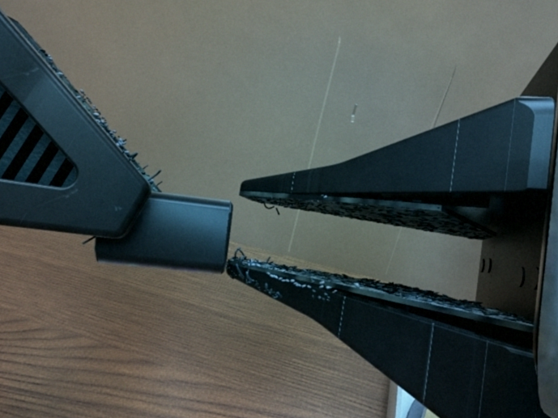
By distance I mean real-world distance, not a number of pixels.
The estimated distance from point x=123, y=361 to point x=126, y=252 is 32.9 cm.
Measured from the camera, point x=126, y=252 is 9.6 cm away.
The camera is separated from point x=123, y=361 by 37.6 cm.
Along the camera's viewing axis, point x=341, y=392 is 38.2 cm out.
